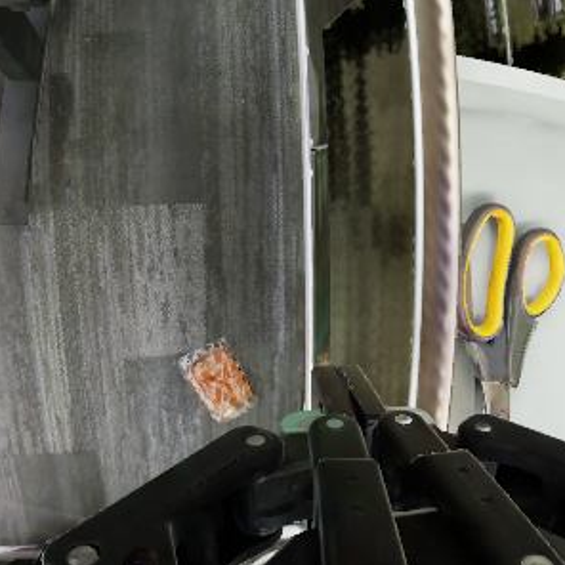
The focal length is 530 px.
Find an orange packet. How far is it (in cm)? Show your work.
Location: (212, 365)
Endpoints: (199, 347), (237, 410)
Size in pixels = sqrt((237 - 199)^2 + (410 - 347)^2) = 74 px
Real size: about 15.7 cm
Distance = focal length * real size / size in pixels = 530 * 15.7 / 74 = 112.4 cm
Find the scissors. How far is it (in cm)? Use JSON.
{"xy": [487, 342], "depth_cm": 25.8}
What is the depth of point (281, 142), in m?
0.99
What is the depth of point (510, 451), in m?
0.10
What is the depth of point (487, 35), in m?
0.34
